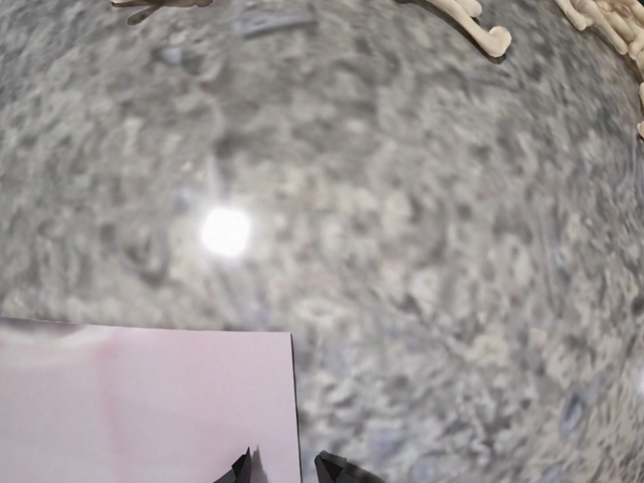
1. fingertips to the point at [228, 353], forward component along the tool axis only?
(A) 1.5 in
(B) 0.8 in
B
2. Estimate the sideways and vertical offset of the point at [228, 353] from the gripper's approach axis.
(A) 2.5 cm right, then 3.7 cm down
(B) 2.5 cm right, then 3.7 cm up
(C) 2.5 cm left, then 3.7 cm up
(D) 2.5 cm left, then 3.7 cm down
C
